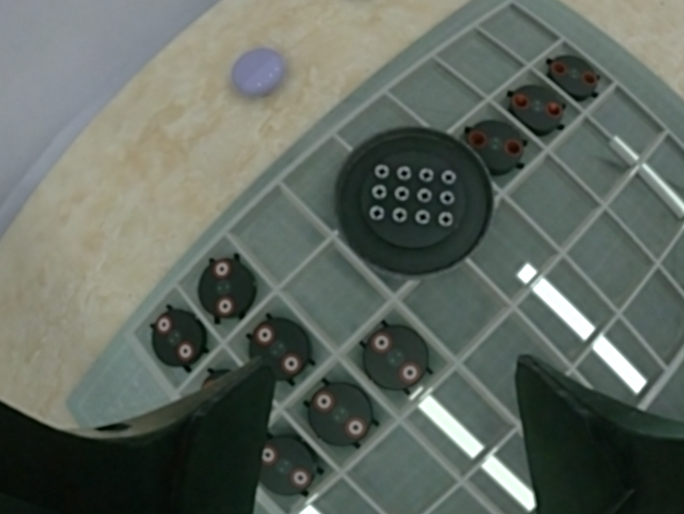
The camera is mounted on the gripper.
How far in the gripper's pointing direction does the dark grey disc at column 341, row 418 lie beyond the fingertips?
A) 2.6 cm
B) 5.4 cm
B
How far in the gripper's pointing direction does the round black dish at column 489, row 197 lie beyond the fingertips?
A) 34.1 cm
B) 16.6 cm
B
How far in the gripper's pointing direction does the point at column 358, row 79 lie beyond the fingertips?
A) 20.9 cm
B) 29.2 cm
B
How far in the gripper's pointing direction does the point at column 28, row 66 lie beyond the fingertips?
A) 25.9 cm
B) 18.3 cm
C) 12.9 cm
A
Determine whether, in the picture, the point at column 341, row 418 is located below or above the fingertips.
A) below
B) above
A
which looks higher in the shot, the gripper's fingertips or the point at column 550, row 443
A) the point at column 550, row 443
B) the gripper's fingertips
B
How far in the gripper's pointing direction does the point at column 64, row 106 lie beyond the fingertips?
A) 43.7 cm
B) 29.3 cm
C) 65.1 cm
B
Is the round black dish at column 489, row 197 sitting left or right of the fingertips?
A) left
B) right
B
